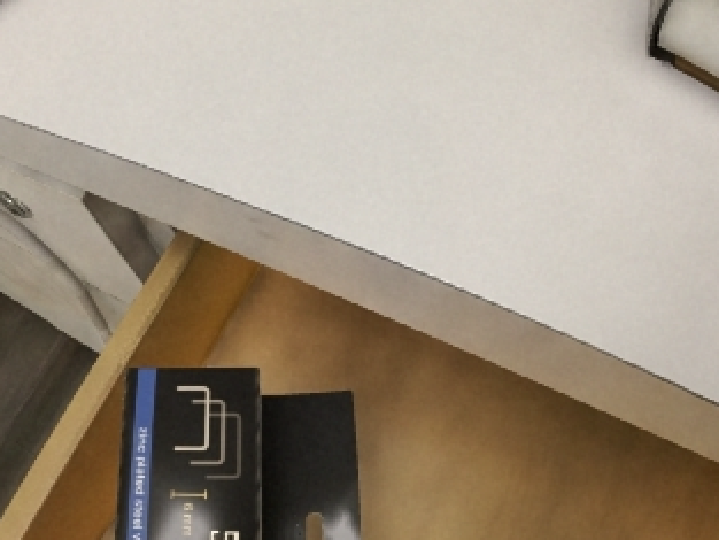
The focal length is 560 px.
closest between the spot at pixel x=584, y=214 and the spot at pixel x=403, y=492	The spot at pixel x=584, y=214
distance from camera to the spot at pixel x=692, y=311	5.4in
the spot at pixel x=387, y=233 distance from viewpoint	5.7in
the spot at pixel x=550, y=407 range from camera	11.2in
